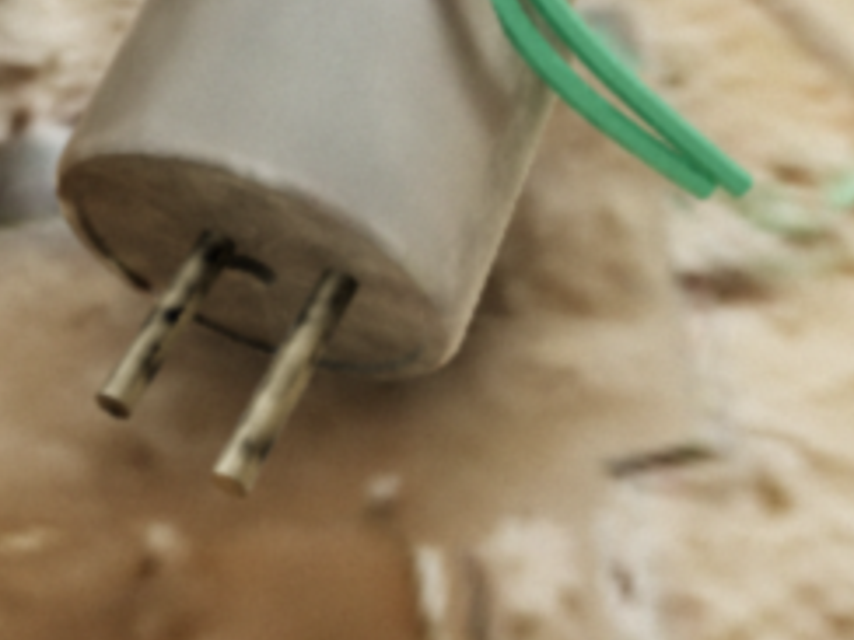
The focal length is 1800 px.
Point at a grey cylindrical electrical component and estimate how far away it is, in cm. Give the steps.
Position in the image: (281, 29)
Endpoints: (122, 35), (506, 226)
Span in the image = √((506 - 122)² + (226 - 35)²) = 429 px
Physical span ≈ 5.8 cm
Depth = focal length · physical span / span in the image = 1800 · 5.8 / 429 = 24.3 cm
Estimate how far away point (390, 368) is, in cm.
25.6
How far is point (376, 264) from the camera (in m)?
0.229
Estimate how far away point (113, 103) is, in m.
0.235
